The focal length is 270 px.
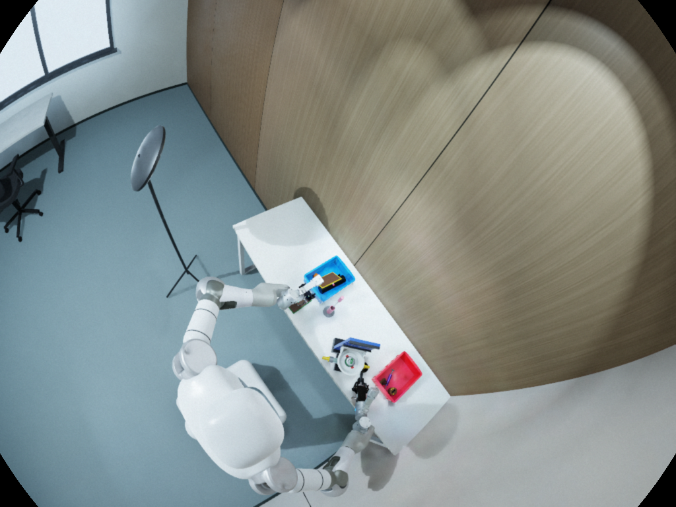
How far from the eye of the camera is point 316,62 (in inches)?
42.61

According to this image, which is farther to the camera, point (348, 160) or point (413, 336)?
point (413, 336)

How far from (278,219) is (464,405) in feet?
5.02

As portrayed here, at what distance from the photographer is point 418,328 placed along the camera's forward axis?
1.39 m

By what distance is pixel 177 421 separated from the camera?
1381mm

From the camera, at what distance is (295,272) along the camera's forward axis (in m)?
1.49

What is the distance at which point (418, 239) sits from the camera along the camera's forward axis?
113.1 centimetres

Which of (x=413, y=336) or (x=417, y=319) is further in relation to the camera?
(x=413, y=336)

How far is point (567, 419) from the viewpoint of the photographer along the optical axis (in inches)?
22.09

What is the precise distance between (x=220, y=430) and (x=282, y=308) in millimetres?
731

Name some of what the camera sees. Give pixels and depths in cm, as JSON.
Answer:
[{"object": "red box", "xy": [404, 374], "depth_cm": 138.6}, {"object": "blue box", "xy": [337, 269], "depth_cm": 157.9}, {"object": "blue rectangular panel", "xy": [352, 348], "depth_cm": 121.0}]

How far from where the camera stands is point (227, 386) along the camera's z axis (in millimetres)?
665

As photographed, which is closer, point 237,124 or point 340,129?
point 340,129

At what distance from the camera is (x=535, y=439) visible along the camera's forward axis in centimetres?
60.6

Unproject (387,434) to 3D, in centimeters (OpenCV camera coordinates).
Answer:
(26.1, 96.3, 120.0)

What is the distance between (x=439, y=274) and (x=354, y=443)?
0.81 metres

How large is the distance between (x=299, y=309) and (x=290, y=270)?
8.87 inches

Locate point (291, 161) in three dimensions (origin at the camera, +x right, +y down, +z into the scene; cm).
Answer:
(-30.1, -59.6, 166.5)
